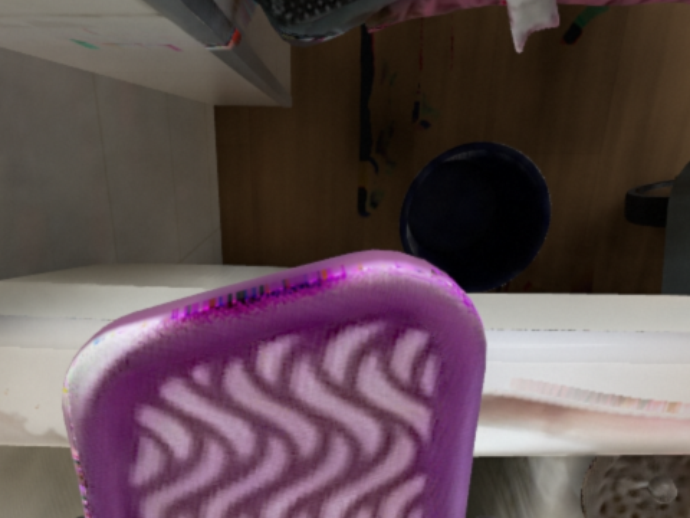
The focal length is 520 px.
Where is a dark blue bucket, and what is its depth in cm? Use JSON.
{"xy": [443, 216], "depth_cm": 92.3}
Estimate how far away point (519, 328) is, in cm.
14.9
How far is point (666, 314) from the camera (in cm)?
16.5
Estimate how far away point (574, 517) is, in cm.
23.4
